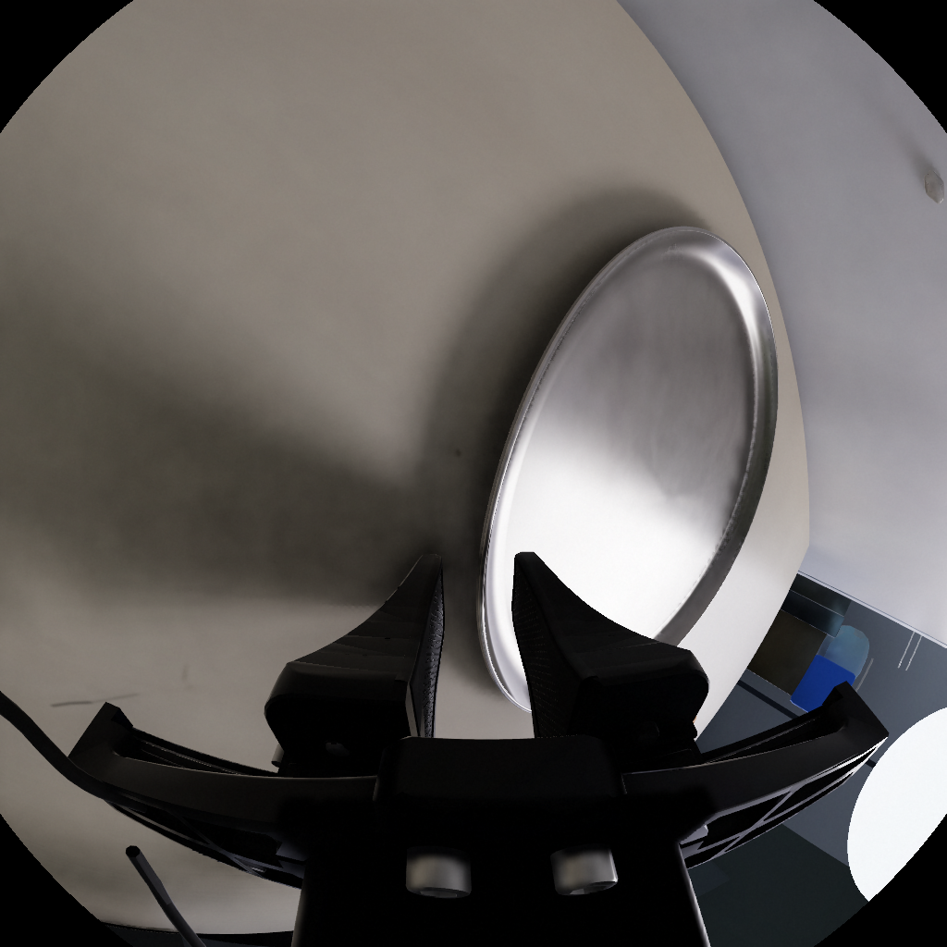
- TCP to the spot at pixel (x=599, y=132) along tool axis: 3.5 cm
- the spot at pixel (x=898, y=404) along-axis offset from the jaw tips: 9.6 cm
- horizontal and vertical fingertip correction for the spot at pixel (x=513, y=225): Right 1.0 cm; up 10.6 cm
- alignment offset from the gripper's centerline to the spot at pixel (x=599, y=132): Right 4.5 cm; up 15.4 cm
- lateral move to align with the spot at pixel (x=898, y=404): Right 36.6 cm
